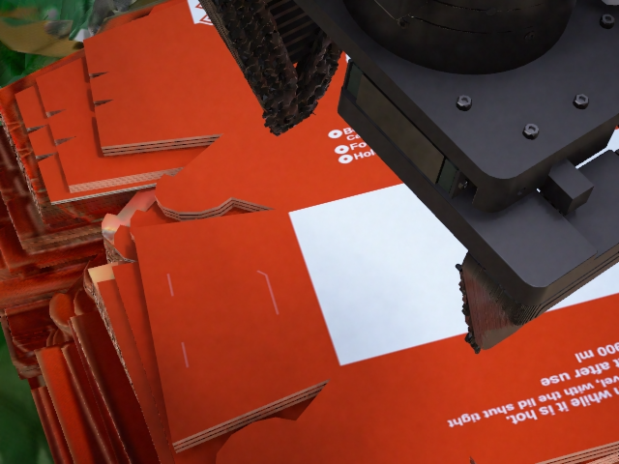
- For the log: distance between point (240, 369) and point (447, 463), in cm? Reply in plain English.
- Going straight from point (240, 369) to point (447, 463) covers 9.7 cm.
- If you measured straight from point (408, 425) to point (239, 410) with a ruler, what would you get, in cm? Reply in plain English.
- Measured point to point, point (408, 425) and point (239, 410) are 6.7 cm apart.
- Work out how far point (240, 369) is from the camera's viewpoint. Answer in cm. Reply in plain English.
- The image puts point (240, 369) at a depth of 53.8 cm.
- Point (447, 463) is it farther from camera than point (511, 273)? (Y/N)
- Y
